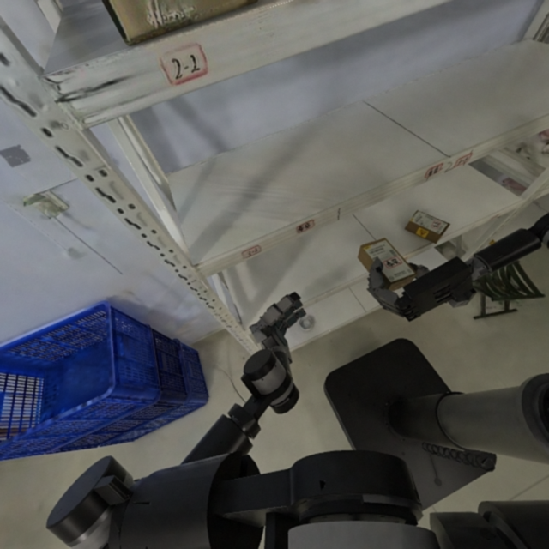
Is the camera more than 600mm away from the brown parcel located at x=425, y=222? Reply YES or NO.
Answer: YES
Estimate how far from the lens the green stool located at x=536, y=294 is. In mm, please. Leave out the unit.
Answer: 1484
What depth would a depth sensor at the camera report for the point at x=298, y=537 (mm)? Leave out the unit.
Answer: 147
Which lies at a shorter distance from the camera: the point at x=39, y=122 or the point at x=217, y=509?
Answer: point at x=217, y=509
